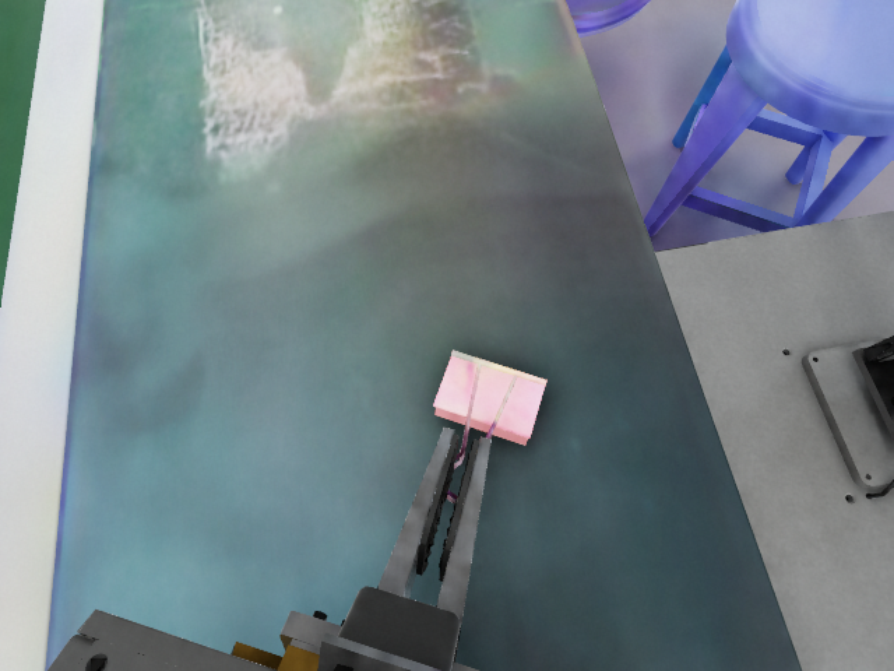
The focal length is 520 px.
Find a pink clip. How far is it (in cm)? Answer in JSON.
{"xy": [509, 413], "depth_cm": 21.9}
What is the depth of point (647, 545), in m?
0.217
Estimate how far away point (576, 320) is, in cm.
25.4
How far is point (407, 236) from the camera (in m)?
0.274
